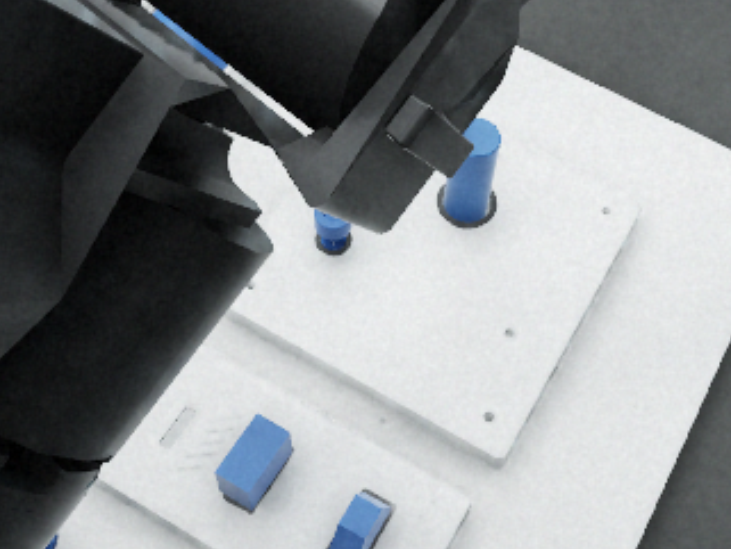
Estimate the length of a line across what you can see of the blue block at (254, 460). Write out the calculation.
Physical span ≈ 2.4 cm
Edges: (229, 496), (278, 426)
Apparent span = √((278 − 229)² + (496 − 426)²) = 85 px
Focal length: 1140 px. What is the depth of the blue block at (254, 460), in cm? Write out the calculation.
Distance from the camera = focal length × physical span / apparent span = 1140 × 2.4 / 85 = 32.2 cm
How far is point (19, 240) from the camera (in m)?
0.151
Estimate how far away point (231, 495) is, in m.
0.337
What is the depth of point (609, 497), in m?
0.362
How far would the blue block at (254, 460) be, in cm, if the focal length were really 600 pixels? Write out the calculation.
Distance from the camera = focal length × physical span / apparent span = 600 × 2.4 / 85 = 16.9 cm
